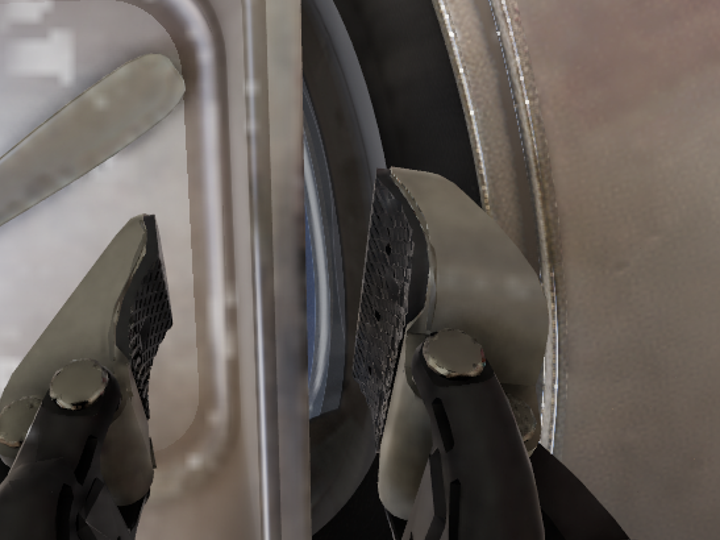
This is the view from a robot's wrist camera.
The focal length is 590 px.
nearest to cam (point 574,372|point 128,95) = point 574,372
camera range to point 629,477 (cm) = 16.3
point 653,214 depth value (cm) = 14.7
